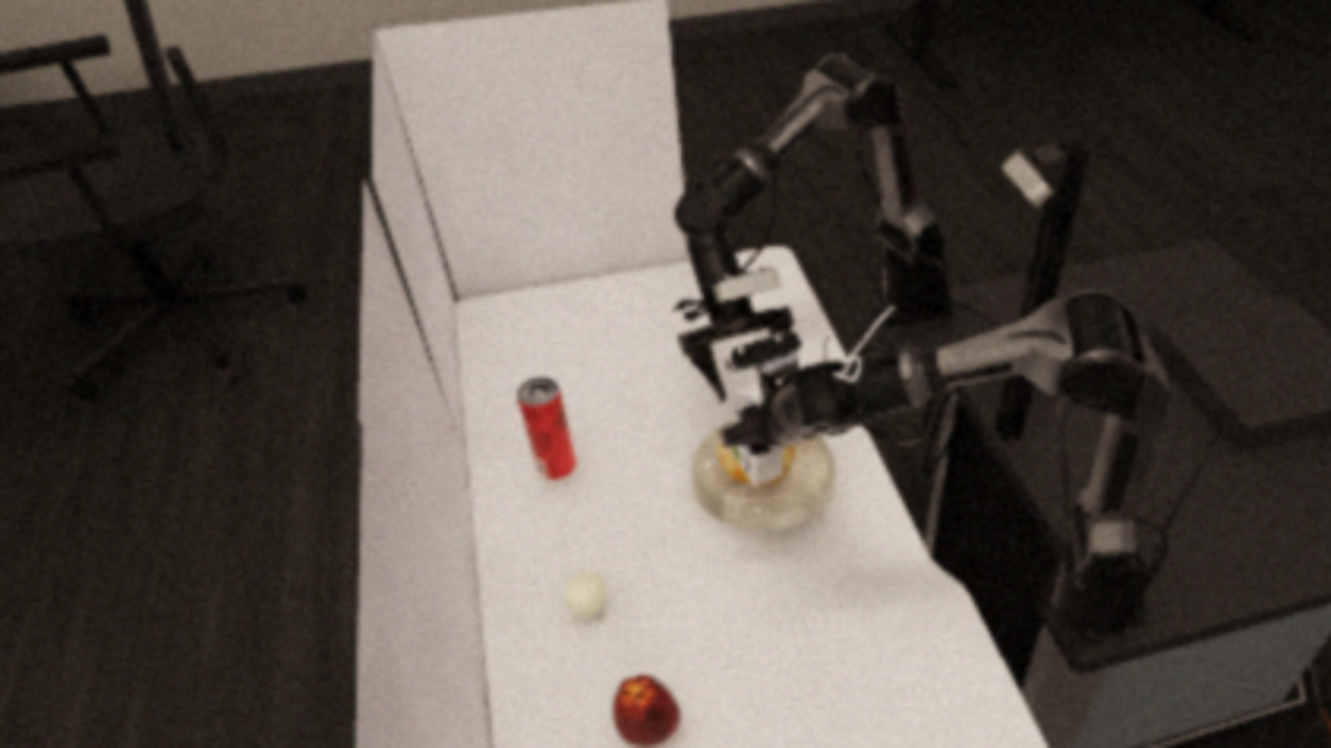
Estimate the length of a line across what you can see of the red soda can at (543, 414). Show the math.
Physical size ≈ 14.6 cm
Endpoints: (534, 378), (559, 479)
Apparent size = √((559 - 534)² + (479 - 378)²) = 104 px
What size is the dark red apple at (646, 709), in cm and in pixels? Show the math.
Physical size ≈ 7.7 cm
Endpoints: (646, 676), (646, 747)
Apparent size = 747 - 676 = 71 px
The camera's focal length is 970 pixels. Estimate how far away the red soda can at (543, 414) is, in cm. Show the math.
Depth = focal length · physical size / apparent size = 970 · 14.6 / 104 = 136.2 cm
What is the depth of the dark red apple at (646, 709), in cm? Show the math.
Depth = focal length · physical size / apparent size = 970 · 7.7 / 71 = 105.2 cm
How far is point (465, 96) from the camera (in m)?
1.41
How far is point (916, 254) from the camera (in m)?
1.42
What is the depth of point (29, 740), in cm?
190.9
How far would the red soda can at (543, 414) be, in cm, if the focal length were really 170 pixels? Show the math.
Depth = focal length · physical size / apparent size = 170 · 14.6 / 104 = 23.9 cm
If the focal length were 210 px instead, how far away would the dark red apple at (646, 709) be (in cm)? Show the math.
Depth = focal length · physical size / apparent size = 210 · 7.7 / 71 = 22.8 cm
